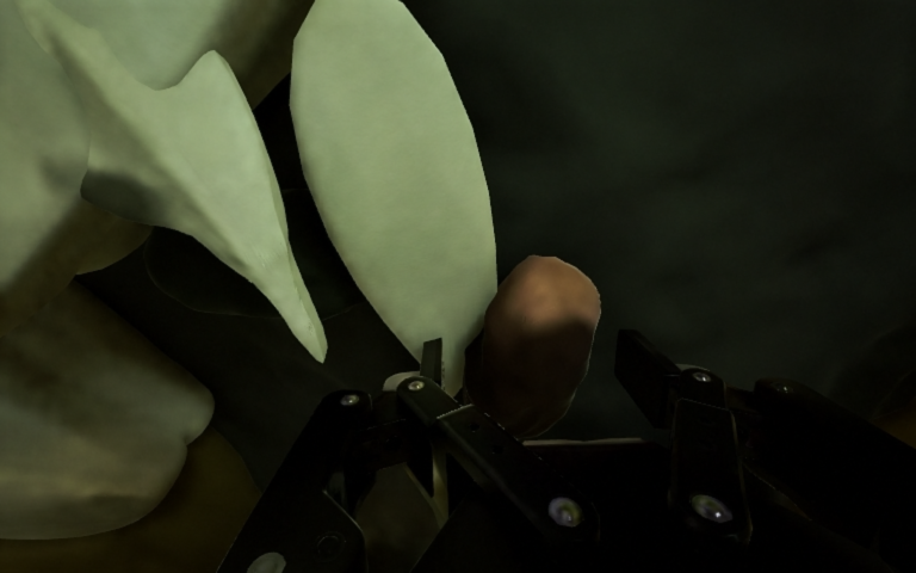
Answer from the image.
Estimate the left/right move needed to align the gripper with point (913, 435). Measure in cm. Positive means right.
25.6
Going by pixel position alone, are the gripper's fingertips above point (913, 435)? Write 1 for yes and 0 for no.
1
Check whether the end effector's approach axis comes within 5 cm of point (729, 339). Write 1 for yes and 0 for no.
0
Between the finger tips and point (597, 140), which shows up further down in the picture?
the finger tips
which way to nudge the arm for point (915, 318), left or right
right
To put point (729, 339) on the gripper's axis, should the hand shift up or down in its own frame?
down
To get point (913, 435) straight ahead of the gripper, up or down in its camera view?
down
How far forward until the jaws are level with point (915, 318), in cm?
3.3
